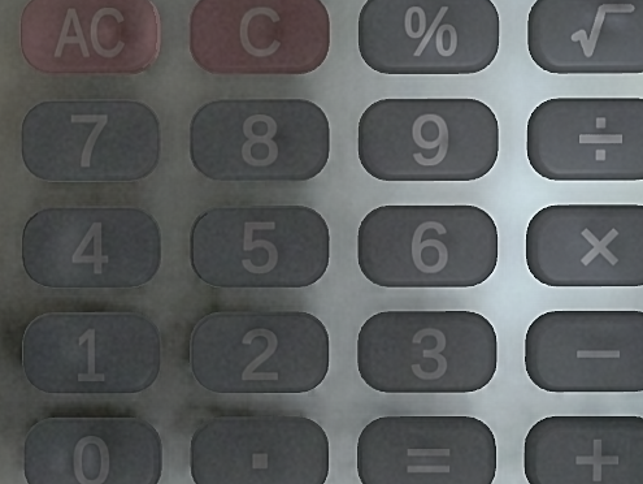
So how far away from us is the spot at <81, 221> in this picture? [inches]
About 4.3 in from the camera.
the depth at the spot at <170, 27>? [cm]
It's about 10.9 cm away.
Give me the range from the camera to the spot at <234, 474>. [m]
About 0.111 m.
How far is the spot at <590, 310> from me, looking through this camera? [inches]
Its depth is about 4.5 in.
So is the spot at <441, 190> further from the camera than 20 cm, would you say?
No.
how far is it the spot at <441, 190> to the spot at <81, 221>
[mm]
Somewhere around 26 mm.
